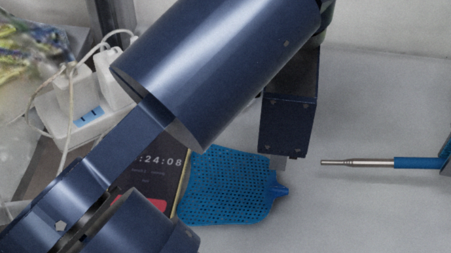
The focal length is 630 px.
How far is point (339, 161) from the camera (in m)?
0.669
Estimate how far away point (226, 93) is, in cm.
34.1
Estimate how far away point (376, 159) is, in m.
0.664
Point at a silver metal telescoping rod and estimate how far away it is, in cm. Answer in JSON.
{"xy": [366, 162], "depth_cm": 66.4}
